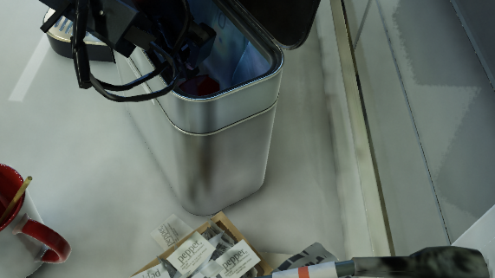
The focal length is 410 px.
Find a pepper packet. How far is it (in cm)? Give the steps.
Pixel: (189, 261)
Endpoints: (176, 268), (205, 239)
Size in pixels = sqrt((205 - 176)**2 + (268 - 239)**2) = 41 px
True size ~ 3.9 cm
Depth = focal length * true size / size in pixels = 410 * 3.9 / 41 = 39.0 cm
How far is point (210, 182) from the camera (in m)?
0.460
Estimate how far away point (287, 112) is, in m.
0.641
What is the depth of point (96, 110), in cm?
61.6
